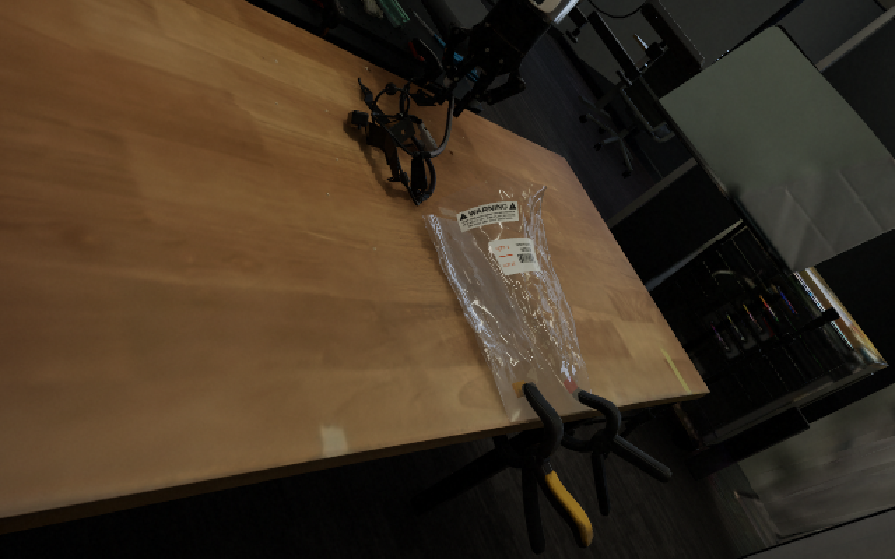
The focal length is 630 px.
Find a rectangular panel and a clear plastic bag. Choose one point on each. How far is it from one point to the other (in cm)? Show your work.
Rectangular panel: pixel (810, 206), depth ~ 170.0 cm
Clear plastic bag: pixel (534, 312), depth ~ 73.8 cm
Offset across the image ~ 90.3 cm
Depth offset = 170.0 - 73.8 = 96.2 cm
Total distance = sqrt(offset across the image**2 + depth offset**2) = sqrt(90.3**2 + 96.2**2) = 131.9 cm
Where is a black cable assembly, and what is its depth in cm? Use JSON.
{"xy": [388, 146], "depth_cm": 78.0}
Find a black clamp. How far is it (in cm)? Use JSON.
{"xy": [595, 445], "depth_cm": 80.0}
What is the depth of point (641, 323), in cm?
117.1
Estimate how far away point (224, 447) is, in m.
0.423
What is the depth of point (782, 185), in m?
1.727
